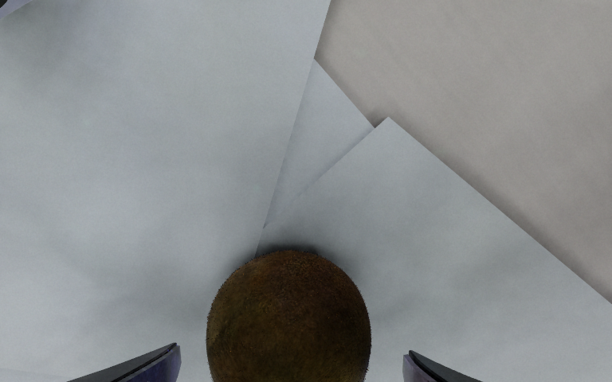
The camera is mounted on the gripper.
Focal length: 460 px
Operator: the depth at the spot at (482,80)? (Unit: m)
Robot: approximately 0.14 m
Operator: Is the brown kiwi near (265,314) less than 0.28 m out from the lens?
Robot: yes
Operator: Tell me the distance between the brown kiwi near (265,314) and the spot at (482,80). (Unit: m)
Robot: approximately 0.10 m
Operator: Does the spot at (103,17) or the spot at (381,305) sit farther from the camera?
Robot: the spot at (381,305)
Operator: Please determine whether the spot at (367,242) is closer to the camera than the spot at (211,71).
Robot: no
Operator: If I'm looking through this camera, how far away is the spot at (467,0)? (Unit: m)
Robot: approximately 0.12 m
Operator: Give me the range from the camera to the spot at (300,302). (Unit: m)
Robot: approximately 0.14 m
